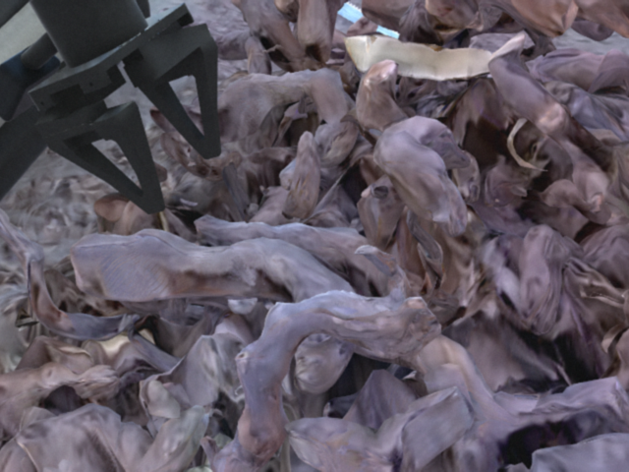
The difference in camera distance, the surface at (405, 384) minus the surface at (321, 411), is -12 cm.
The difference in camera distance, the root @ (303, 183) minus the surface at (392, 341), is 25 cm.
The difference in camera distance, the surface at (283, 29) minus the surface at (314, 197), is 16 cm.
